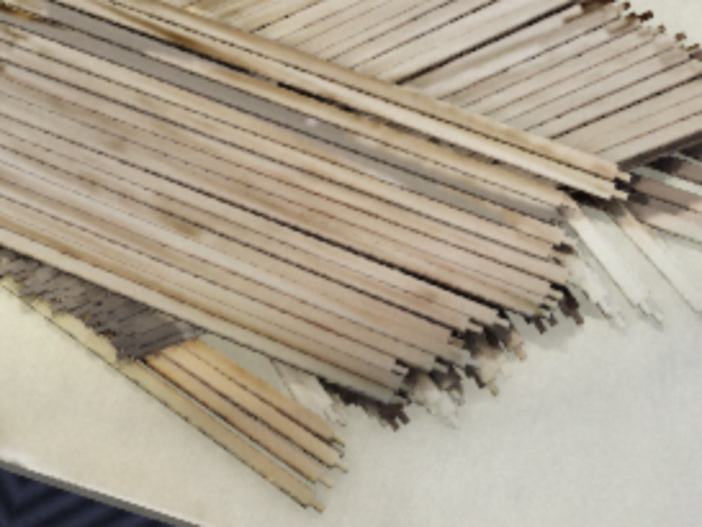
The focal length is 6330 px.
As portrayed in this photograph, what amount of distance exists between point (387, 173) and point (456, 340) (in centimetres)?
13.0

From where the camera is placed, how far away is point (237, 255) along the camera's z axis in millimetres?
4487

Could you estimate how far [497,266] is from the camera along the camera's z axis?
176.58 inches

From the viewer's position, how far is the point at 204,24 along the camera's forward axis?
451.2cm

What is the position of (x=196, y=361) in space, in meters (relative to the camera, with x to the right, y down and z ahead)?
(-0.109, 0.069, 4.490)

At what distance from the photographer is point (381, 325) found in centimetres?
447.5

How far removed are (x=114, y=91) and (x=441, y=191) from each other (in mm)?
244

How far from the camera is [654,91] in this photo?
14.807ft

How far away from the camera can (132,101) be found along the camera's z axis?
4.508 m

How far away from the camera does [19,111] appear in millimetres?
4507

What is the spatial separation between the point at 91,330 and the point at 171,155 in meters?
0.137

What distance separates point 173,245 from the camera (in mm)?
4488

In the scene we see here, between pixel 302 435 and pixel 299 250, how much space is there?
0.131 meters

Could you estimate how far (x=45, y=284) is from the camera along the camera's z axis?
4497 millimetres

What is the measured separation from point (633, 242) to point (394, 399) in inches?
8.29

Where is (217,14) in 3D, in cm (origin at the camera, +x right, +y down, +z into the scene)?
(-9.6, -17.8, 452.4)

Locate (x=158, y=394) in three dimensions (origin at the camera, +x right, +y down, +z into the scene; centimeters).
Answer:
(-13.7, 9.3, 449.1)

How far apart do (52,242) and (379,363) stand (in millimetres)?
248
